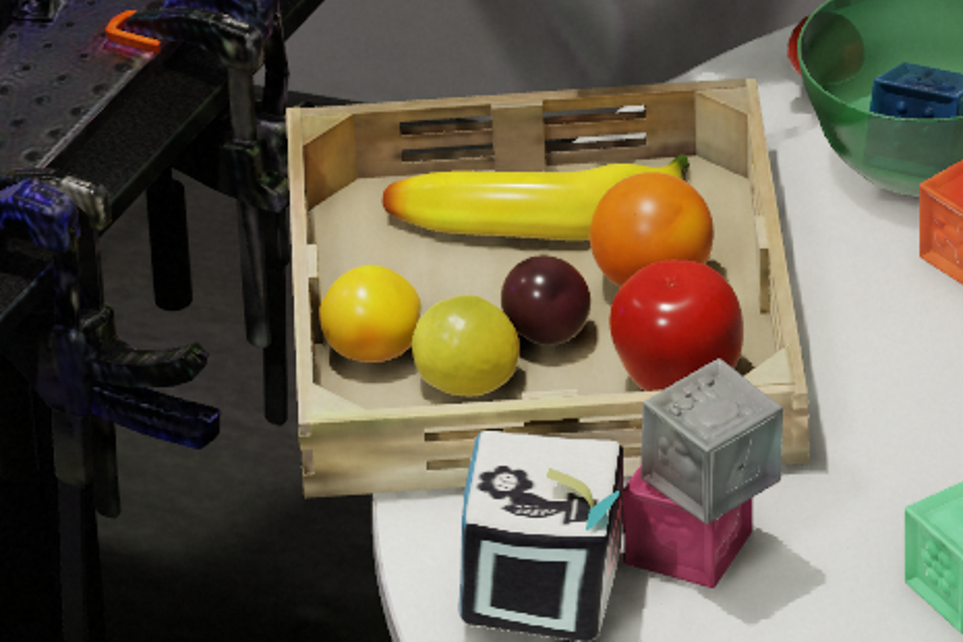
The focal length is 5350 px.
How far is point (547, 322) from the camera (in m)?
3.04
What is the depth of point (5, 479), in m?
3.21
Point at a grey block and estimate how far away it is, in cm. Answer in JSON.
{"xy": [684, 450], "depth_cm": 285.5}
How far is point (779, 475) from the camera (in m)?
2.89
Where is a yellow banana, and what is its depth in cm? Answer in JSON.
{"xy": [493, 193], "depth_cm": 314.0}
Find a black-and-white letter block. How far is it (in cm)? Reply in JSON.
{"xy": [572, 498], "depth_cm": 284.7}
